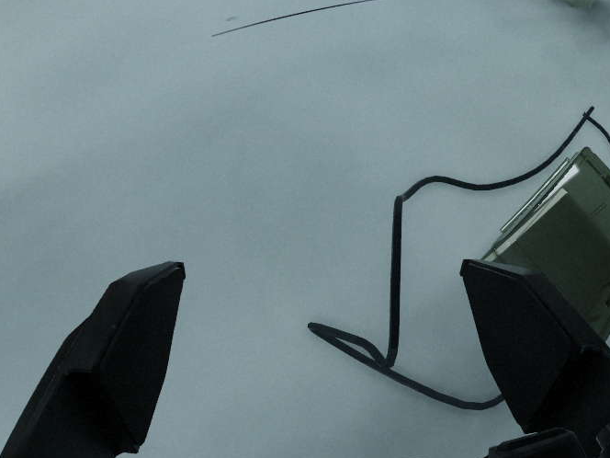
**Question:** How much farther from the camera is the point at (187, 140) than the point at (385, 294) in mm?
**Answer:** Close to 56mm.

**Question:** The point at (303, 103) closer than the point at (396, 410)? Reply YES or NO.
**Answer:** NO

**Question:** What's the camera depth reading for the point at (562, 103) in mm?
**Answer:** About 379mm from the camera.

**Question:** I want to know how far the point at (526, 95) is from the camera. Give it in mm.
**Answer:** 379mm from the camera.

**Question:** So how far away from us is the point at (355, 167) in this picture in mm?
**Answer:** 321mm, roughly.

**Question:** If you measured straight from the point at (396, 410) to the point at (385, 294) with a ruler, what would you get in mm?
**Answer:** Looks like 86mm.

